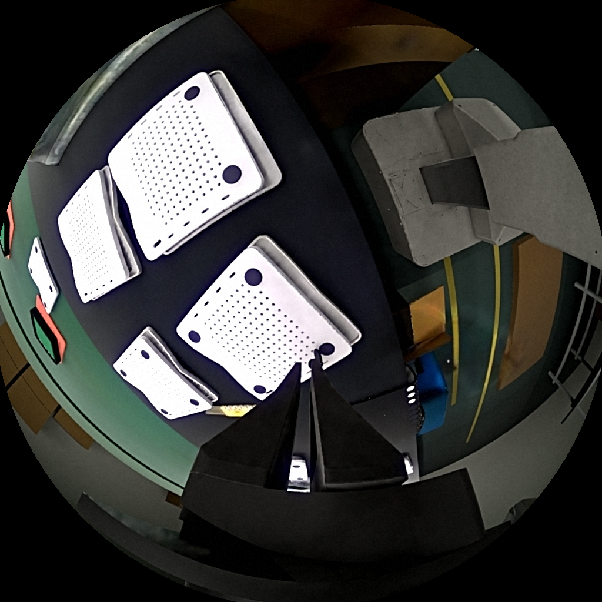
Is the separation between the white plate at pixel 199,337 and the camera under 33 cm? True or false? True.
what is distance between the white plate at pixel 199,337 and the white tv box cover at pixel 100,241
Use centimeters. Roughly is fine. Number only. 13
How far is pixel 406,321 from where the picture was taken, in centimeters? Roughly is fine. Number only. 65
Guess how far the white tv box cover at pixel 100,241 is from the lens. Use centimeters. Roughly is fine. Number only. 12
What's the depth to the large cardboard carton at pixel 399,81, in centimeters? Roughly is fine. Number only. 31
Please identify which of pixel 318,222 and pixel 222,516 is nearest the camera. pixel 222,516
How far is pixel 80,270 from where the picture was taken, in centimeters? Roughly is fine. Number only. 13
